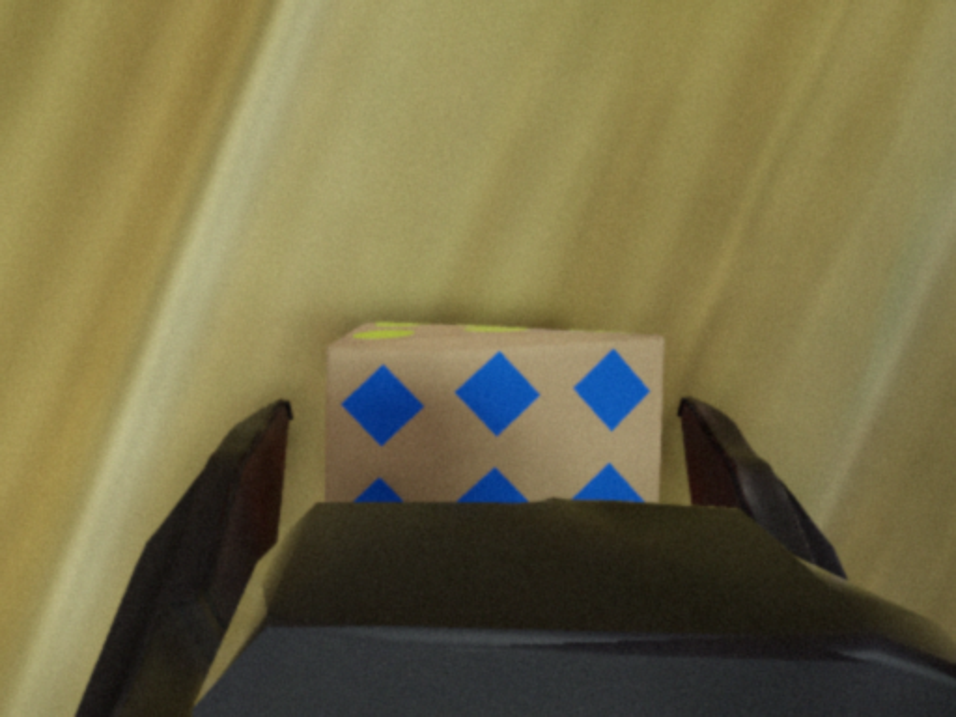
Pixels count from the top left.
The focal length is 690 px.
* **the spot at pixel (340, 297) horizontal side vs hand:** Left
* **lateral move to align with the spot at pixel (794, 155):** Right: 7 cm
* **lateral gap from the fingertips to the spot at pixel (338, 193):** Left: 3 cm
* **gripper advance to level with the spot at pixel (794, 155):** 5 cm
